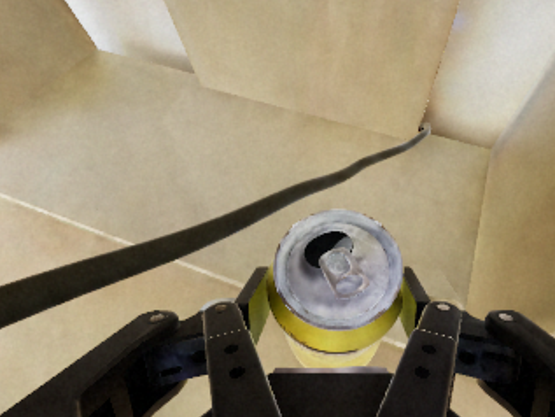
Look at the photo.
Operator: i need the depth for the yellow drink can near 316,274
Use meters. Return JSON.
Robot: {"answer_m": 0.122}
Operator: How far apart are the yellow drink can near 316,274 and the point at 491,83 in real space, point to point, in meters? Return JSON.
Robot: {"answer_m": 0.318}
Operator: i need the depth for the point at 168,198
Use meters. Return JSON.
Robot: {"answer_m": 0.348}
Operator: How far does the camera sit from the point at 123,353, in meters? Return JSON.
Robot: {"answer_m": 0.088}
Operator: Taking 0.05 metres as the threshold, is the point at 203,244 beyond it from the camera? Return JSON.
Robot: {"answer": true}
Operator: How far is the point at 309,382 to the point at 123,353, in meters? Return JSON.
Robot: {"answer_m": 0.051}
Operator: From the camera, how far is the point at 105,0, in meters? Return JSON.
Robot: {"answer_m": 0.478}
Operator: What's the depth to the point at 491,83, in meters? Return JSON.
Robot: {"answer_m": 0.287}
